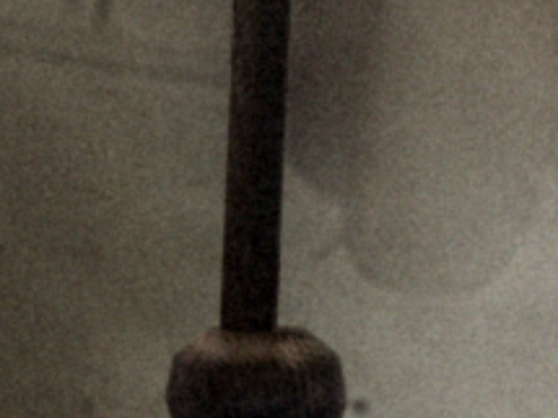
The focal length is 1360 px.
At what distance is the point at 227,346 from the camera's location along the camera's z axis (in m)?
0.14

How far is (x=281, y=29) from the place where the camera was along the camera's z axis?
14.3 cm

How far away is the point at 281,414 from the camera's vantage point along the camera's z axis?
0.14m

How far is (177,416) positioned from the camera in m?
0.14

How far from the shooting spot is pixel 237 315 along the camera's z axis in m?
0.14

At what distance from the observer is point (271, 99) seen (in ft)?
0.47
